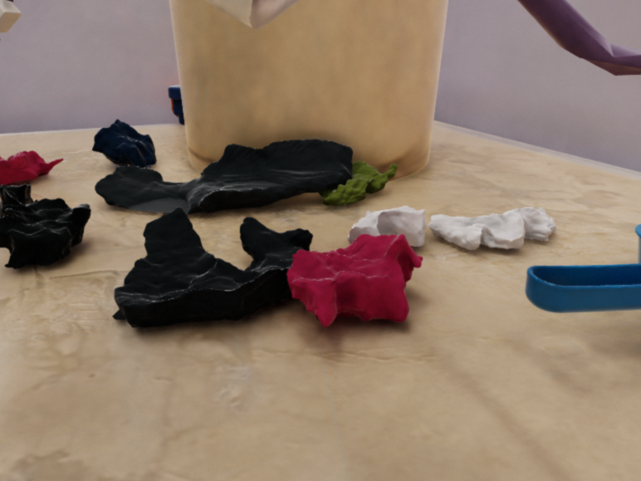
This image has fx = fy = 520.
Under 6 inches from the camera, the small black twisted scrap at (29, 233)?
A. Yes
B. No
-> B
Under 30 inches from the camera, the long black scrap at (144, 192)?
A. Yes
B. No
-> A
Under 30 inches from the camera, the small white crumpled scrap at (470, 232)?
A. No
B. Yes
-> B
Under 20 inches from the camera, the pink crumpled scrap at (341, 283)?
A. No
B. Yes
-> B
